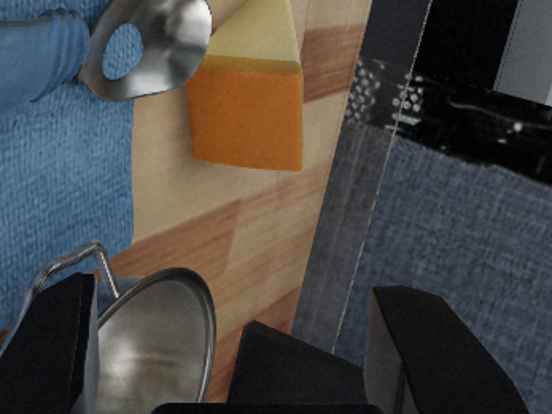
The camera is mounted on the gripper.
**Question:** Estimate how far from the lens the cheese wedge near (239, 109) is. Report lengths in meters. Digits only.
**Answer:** 0.290

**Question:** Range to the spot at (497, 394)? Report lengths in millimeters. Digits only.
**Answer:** 152

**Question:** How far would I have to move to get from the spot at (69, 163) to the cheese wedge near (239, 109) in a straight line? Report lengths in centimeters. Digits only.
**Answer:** 6.8

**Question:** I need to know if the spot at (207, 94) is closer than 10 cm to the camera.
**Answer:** No

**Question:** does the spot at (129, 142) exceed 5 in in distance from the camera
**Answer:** Yes

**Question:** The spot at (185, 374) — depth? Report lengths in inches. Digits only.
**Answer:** 11.8

